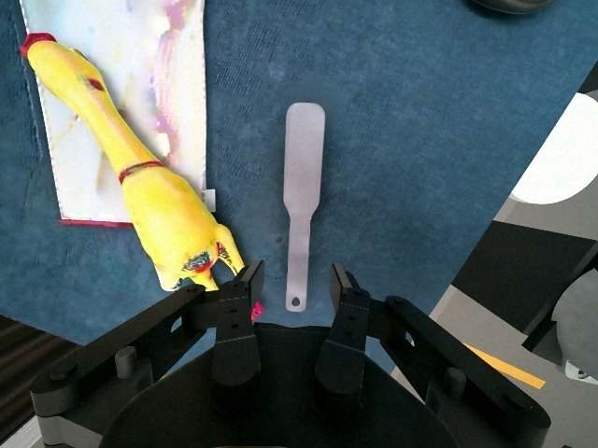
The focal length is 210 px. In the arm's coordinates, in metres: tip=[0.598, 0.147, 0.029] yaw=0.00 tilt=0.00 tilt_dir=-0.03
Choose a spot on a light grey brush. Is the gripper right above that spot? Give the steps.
Light grey brush: pixel (305, 170)
Going straight down, the gripper lands at: (298, 249)
Error right in the picture ≈ 0.002 m
Error up in the picture ≈ 0.080 m
Picture right, in the arm's axes = (cos(yaw), sin(yaw)) = (cos(0.00), sin(0.00)) = (1.000, 0.000)
Picture up, in the arm's axes = (-sin(yaw), cos(yaw)) = (0.000, 1.000)
Move = error right · picture right + error up · picture up = 0.002 · (1.000, 0.000) + 0.080 · (0.000, 1.000) = (0.002, 0.080) m
Goal = tip + move = (0.598, 0.147) + (0.002, 0.080) = (0.600, 0.227) m
Distance to move = √(0.002² + 0.080²) = 0.080 m
Lined up (within 0.02 m)? 0.080 ≥ 0.02, so no
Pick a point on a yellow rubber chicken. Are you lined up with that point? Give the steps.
Yellow rubber chicken: pixel (153, 205)
Going straight down, the gripper lands at: (298, 249)
Error right in the picture ≈ -0.131 m
Error up in the picture ≈ 0.040 m
Picture right, in the arm's axes = (cos(yaw), sin(yaw)) = (cos(0.00), sin(0.00)) = (1.000, 0.000)
Picture up, in the arm's axes = (-sin(yaw), cos(yaw)) = (0.000, 1.000)
Move = error right · picture right + error up · picture up = -0.131 · (1.000, 0.000) + 0.040 · (0.000, 1.000) = (-0.131, 0.040) m
Goal = tip + move = (0.598, 0.147) + (-0.131, 0.040) = (0.467, 0.187) m
Distance to move = √((-0.131)² + 0.040²) = 0.137 m
Lined up (within 0.02 m)? 0.137 ≥ 0.02, so no
